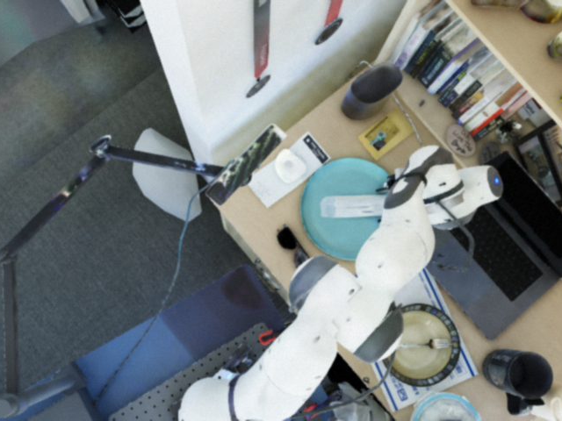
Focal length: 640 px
The z-distance from the camera to the stone at [466, 143] is 5 ft.
Seen from the camera, the black mug at [499, 363] lies at a depth of 5 ft.
Comparing how far the spot at [37, 181] and the white wrapper at [371, 203] are from the camera, the farther is the spot at [37, 181].
Taking depth into account, the dark speaker at [371, 87] and the book at [522, 89] are 1 ft apart.
